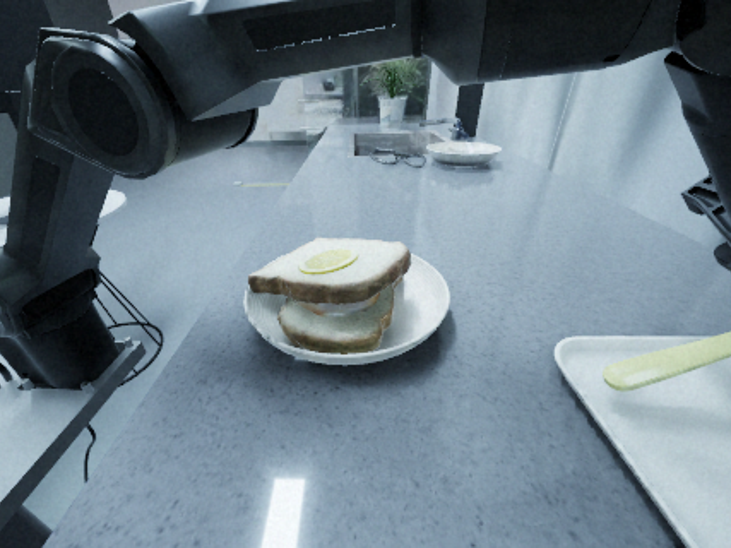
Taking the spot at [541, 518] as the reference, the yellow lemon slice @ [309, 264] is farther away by 0.117 meters.
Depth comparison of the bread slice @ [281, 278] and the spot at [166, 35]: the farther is the bread slice @ [281, 278].
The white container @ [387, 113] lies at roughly 1.607 meters from the camera.
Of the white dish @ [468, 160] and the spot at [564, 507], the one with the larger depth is the white dish @ [468, 160].
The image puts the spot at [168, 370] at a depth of 0.255 meters.
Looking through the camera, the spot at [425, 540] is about 0.166 meters away.
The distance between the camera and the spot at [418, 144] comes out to 1.535 meters.
